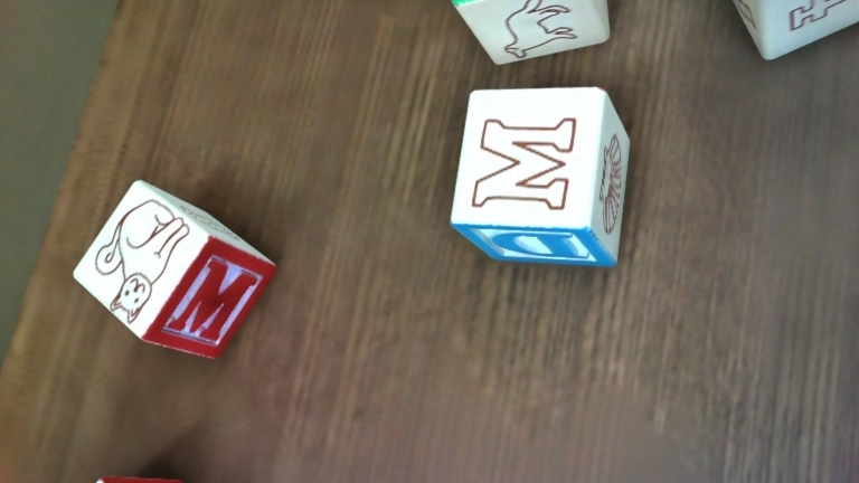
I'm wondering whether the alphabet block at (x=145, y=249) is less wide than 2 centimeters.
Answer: No.
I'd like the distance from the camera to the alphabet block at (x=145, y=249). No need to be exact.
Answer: 21 centimeters.
